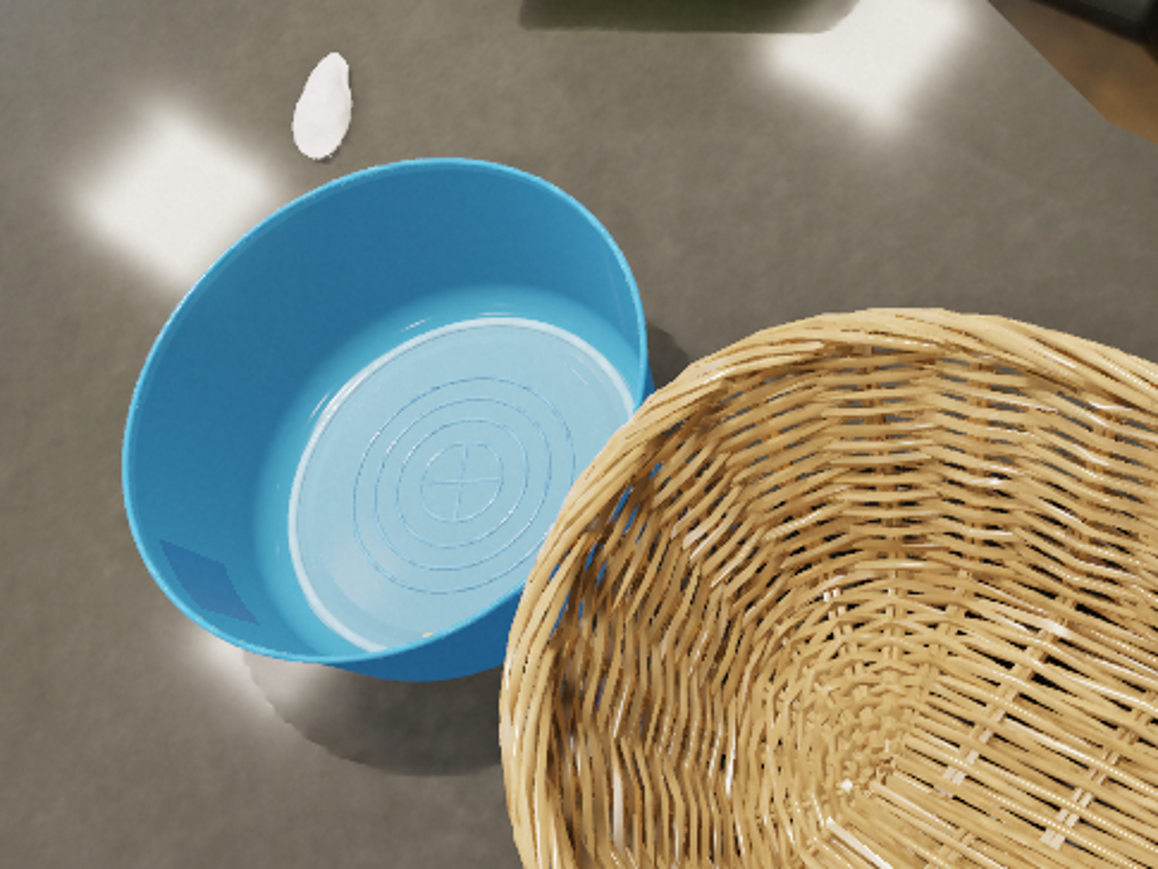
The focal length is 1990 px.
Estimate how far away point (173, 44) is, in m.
0.548
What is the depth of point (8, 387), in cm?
50.8
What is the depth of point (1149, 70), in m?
0.216
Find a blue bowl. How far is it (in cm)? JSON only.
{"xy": [321, 414], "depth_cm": 47.8}
